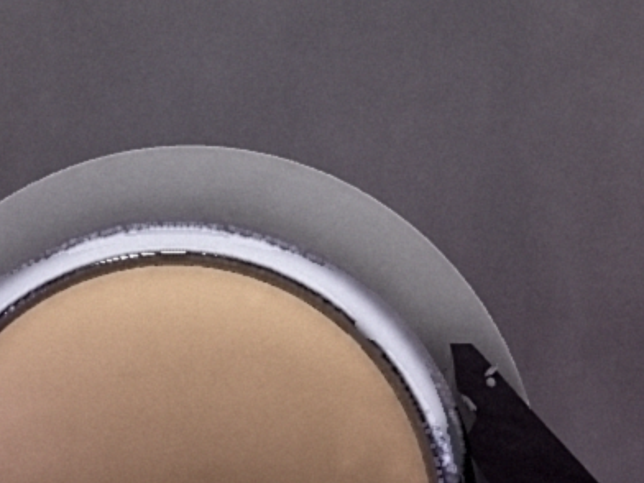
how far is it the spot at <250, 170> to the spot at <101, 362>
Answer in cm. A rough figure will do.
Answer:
~3 cm.
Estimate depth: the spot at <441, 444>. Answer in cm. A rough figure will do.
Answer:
~10 cm.
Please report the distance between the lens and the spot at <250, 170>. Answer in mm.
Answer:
~123 mm.
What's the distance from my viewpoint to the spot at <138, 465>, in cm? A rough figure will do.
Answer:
~9 cm.
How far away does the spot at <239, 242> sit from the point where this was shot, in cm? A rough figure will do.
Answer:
~10 cm.
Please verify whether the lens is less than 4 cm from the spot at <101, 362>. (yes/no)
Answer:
No.
